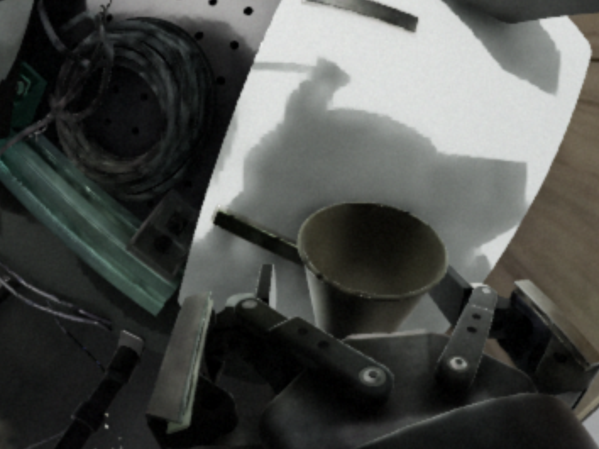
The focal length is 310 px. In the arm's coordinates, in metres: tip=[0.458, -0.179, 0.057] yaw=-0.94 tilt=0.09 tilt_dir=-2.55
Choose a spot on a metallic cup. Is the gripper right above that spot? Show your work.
Metallic cup: pixel (378, 278)
Going straight down, the gripper lands at: (349, 257)
Offset right in the picture ≈ 0.019 m
Offset up in the picture ≈ -0.014 m
Picture right, in the arm's axes = (cos(yaw), sin(yaw)) = (cos(-0.94), sin(-0.94)) = (0.590, -0.808)
Picture up, in the arm's axes = (-sin(yaw), cos(yaw)) = (0.808, 0.590)
Move = offset right * picture right + offset up * picture up = 0.019 * (0.590, -0.808) + (-0.014) * (0.808, 0.590) = (0.000, -0.024) m
Target = tip + move = (0.458, -0.179) + (0.000, -0.024) = (0.458, -0.203) m
Distance to move = sqrt(0.000^2 + (-0.024)^2) = 0.024 m
Lined up (within 0.02 m)? 0.024 >= 0.02, so no
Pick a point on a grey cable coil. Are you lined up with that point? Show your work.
Grey cable coil: pixel (110, 170)
Going straight down, the gripper lands at: (349, 257)
Offset right in the picture ≈ -0.159 m
Offset up in the picture ≈ 0.054 m
Picture right, in the arm's axes = (cos(yaw), sin(yaw)) = (cos(-0.94), sin(-0.94)) = (0.590, -0.808)
Picture up, in the arm's axes = (-sin(yaw), cos(yaw)) = (0.808, 0.590)
Move = offset right * picture right + offset up * picture up = -0.159 * (0.590, -0.808) + 0.054 * (0.808, 0.590) = (-0.050, 0.160) m
Target = tip + move = (0.458, -0.179) + (-0.050, 0.160) = (0.408, -0.019) m
Distance to move = sqrt((-0.050)^2 + 0.160^2) = 0.168 m
Lined up (within 0.02 m)? 0.168 >= 0.02, so no
